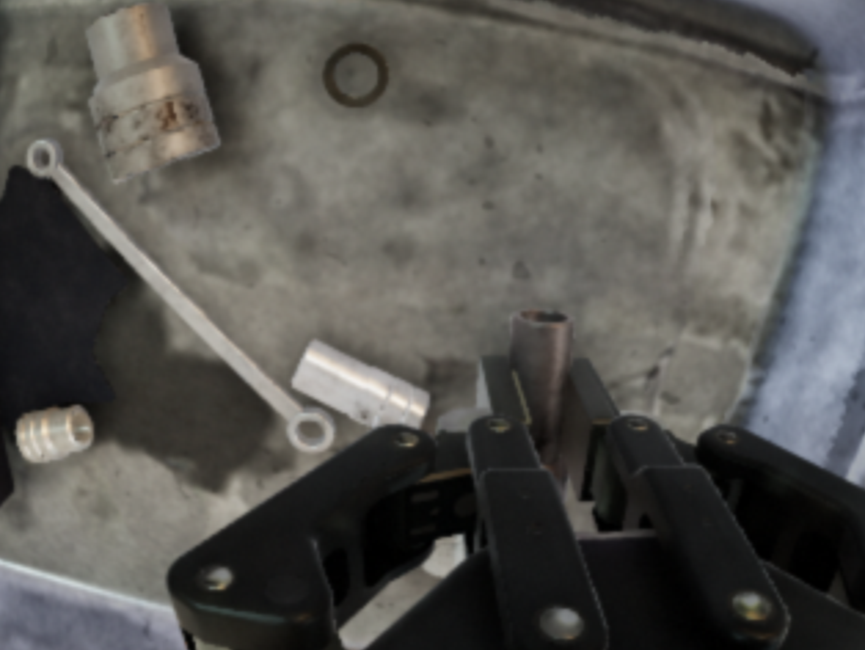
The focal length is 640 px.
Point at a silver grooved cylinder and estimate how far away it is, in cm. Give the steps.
Position in the image: (320, 381)
Edge pixels: (300, 361), (420, 421)
Size in pixels = sqrt((420 - 300)^2 + (421 - 361)^2) = 134 px
True size: about 3.8 cm
Depth = focal length * true size / size in pixels = 640 * 3.8 / 134 = 18.1 cm
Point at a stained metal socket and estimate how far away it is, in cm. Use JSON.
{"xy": [150, 106], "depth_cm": 13.7}
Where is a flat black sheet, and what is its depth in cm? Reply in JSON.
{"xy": [53, 359], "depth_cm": 19.0}
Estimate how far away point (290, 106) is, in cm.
16.6
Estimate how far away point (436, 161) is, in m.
0.17
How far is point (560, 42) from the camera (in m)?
0.16
